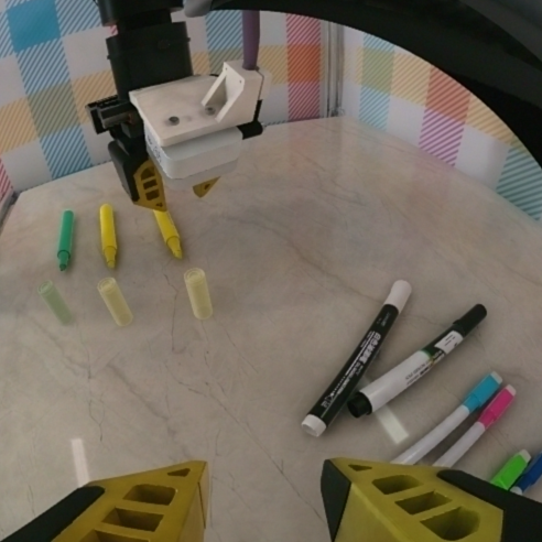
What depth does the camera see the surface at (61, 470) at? 140 millimeters
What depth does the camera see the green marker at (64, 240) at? 291 millimeters
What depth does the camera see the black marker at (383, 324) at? 214 millimeters
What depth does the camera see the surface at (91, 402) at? 180 millimeters
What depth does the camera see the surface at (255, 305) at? 248 millimeters
